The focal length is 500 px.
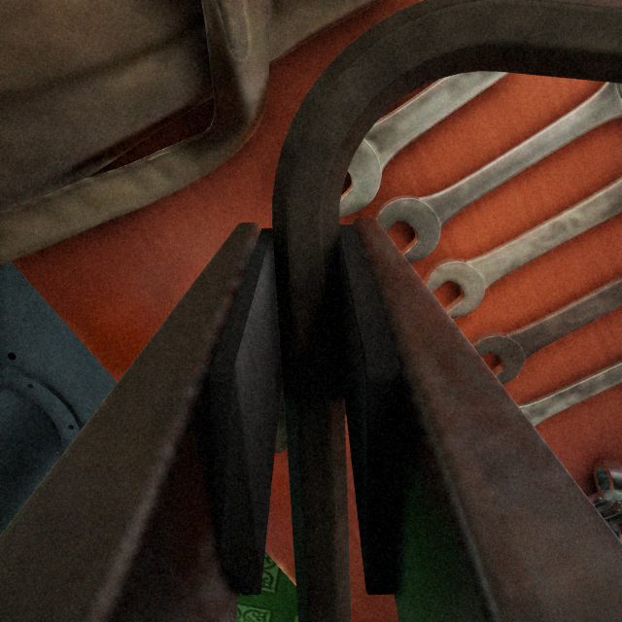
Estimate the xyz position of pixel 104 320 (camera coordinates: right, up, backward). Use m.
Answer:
(-0.104, -0.005, -0.250)

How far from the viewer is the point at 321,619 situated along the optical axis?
9.6 centimetres

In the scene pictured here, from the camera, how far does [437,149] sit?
21.6 centimetres

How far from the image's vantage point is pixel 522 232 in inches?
9.11

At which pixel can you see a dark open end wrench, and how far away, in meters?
[567,315], 0.242 meters

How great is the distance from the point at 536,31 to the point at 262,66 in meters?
0.118

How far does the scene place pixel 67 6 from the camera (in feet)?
0.444

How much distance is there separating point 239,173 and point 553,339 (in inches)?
6.79

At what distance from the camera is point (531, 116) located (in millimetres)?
211

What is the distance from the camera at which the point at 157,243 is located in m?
0.234

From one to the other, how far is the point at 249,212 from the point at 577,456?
22.9cm

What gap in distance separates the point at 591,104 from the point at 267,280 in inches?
7.64

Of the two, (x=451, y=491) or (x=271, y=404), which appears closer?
(x=451, y=491)

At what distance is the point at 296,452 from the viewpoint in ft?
0.287

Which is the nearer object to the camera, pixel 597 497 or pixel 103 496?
pixel 103 496

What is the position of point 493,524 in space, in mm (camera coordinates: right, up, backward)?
(9, -11, -25)

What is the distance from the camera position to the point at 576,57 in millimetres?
70

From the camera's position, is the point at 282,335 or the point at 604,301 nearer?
the point at 282,335
